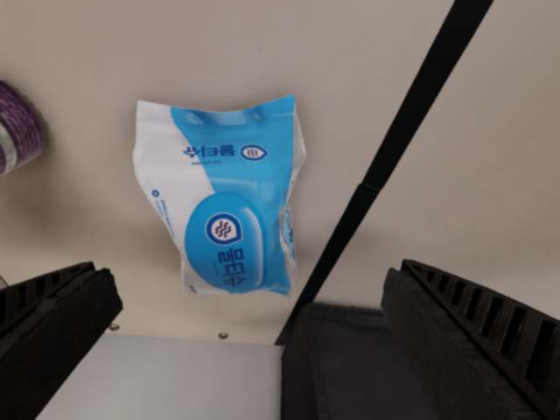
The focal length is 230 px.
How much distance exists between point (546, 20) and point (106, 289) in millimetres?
225

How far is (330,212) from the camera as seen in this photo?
0.185 meters

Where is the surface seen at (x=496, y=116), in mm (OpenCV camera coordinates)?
(132, -57, 141)

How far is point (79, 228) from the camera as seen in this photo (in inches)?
7.52

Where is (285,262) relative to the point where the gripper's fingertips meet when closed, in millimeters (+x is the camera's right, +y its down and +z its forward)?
(14, 9, 75)

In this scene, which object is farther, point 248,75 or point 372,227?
point 372,227

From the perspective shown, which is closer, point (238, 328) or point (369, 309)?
point (369, 309)

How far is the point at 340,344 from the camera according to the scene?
0.252 metres

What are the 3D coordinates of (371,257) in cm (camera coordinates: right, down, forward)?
(8.8, 4.6, 22.2)

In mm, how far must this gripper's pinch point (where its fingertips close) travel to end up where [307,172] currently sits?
100

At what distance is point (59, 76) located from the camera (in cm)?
12.3

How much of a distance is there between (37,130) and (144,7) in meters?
0.094

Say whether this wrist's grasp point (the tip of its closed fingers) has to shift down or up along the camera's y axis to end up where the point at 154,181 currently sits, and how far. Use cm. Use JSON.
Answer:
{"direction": "up", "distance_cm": 4.0}

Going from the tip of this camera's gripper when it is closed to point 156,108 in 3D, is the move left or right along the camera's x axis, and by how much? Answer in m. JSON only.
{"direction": "left", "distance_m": 0.051}

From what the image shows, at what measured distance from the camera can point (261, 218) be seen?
115 mm

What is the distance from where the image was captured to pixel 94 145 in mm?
147

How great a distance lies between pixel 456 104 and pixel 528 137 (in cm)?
6.1

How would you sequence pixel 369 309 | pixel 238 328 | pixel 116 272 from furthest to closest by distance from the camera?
1. pixel 238 328
2. pixel 369 309
3. pixel 116 272

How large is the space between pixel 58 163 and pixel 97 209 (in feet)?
0.132

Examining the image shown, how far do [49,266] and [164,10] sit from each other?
0.250 metres

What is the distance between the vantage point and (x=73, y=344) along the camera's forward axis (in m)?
0.065

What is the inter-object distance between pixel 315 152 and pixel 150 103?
0.097 metres

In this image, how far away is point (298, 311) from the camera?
0.933 feet

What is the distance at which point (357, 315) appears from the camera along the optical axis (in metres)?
0.281

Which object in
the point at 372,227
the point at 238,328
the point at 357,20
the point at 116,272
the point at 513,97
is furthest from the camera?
the point at 238,328

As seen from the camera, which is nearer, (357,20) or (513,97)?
(357,20)

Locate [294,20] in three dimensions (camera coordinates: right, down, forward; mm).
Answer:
(7, -91, 110)
